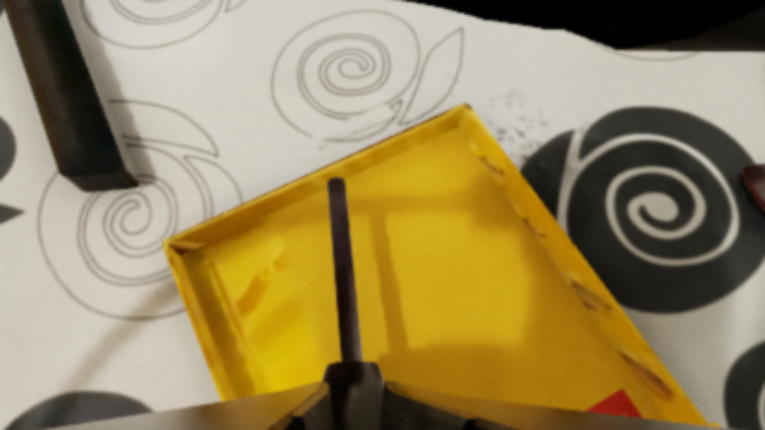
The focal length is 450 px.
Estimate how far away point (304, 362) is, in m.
0.13
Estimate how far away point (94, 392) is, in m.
0.13
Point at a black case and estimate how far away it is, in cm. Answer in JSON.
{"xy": [74, 135], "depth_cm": 14.2}
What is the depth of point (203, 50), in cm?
16.7
